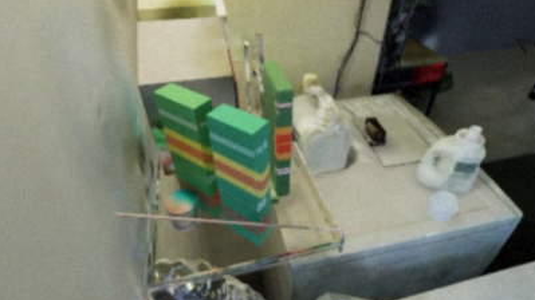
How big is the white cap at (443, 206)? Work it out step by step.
Real span ≈ 8.5 cm
Endpoints: (443, 190), (443, 222)
Span in pixels = 222 - 190 = 32 px
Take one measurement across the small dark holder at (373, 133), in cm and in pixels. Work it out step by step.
Real span ≈ 11.1 cm
Endpoints: (365, 120), (382, 145)
Span in pixels = √((382 - 365)² + (145 - 120)²) = 30 px
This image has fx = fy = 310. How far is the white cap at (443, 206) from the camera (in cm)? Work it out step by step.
Distance from the camera = focal length · real span / span in pixels = 310 · 8.5 / 32 = 82.3 cm
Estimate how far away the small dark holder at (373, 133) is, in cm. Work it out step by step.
Distance from the camera = focal length · real span / span in pixels = 310 · 11.1 / 30 = 114.7 cm
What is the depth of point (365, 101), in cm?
131.9
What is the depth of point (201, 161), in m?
0.439
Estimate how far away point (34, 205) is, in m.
0.205
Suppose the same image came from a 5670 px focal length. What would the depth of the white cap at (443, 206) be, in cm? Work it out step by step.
Distance from the camera = focal length · real span / span in pixels = 5670 · 8.5 / 32 = 1506.1 cm
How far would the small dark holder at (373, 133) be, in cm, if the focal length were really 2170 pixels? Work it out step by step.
Distance from the camera = focal length · real span / span in pixels = 2170 · 11.1 / 30 = 802.9 cm
